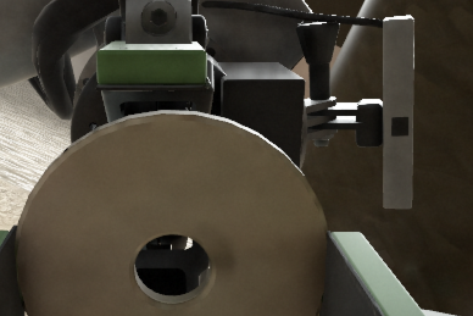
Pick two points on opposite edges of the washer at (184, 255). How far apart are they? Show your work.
True size ≈ 6.0 cm
Endpoints: (14, 246), (325, 264)
Size in the image = sqrt((325 - 14)^2 + (264 - 246)^2) = 312 px
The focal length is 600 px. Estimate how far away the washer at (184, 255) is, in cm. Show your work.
Distance from the camera = focal length * true size / size in the image = 600 * 6.0 / 312 = 11.5 cm
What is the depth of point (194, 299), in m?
0.120
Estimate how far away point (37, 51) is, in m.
0.322
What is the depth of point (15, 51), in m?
0.350
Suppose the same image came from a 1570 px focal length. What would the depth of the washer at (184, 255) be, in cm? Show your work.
Distance from the camera = focal length * true size / size in the image = 1570 * 6.0 / 312 = 30.2 cm
